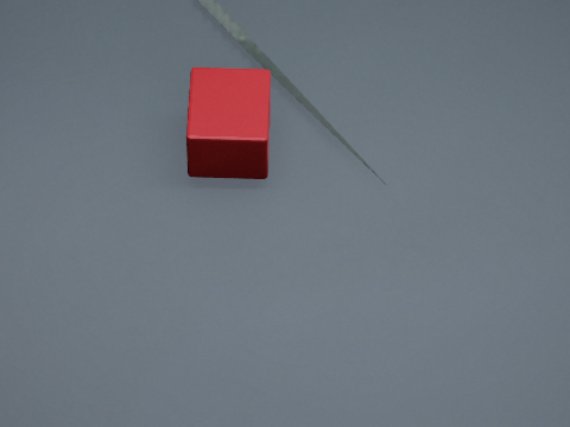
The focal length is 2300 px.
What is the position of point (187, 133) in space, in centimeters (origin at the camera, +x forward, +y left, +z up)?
(67.3, 2.9, 2.3)

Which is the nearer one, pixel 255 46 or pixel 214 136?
pixel 214 136

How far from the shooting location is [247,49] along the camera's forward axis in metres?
0.717

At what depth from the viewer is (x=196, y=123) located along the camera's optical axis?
26.57 inches

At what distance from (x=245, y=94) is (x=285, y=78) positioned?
3.2 centimetres

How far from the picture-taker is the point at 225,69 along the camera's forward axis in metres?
0.687

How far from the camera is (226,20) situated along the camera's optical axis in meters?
0.724

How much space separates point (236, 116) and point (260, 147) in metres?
0.012

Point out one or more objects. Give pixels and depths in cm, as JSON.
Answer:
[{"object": "small red block", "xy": [221, 97], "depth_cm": 68.0}]

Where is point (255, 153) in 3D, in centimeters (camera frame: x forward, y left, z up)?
(67.7, 0.9, 1.8)

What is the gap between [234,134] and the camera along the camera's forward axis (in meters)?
0.673

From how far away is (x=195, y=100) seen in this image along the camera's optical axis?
0.680m

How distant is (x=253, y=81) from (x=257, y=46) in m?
0.036

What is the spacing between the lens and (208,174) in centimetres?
68.6

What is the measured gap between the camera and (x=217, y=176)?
68.7 centimetres
